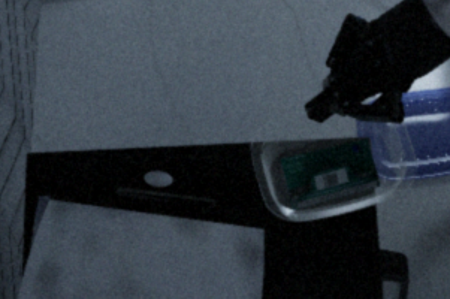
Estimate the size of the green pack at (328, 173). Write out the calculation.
Real size ≈ 9.3 cm
Edge pixels: (285, 184), (373, 162)
Size in the image = √((373 − 285)² + (184 − 162)²) = 91 px
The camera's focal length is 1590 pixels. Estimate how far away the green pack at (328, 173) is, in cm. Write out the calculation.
Distance from the camera = focal length × real size ÷ size in the image = 1590 × 9.3 ÷ 91 = 162.5 cm
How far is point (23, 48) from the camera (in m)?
2.032
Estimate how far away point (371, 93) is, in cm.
157.3
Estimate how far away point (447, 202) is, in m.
1.982
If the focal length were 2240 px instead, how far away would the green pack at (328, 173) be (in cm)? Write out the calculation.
Distance from the camera = focal length × real size ÷ size in the image = 2240 × 9.3 ÷ 91 = 228.9 cm
